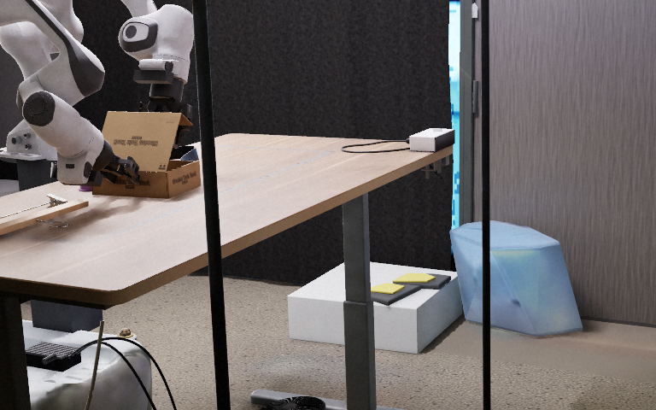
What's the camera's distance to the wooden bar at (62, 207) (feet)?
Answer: 7.4 ft
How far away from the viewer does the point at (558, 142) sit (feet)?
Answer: 13.2 ft
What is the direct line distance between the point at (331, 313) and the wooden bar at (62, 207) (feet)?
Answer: 5.9 ft
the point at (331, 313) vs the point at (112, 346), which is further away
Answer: the point at (331, 313)
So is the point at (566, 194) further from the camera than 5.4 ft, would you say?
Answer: yes
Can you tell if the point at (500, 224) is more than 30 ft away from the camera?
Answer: no
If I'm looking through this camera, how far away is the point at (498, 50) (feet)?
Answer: 13.3 ft
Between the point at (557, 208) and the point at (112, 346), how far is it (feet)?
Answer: 6.3 ft
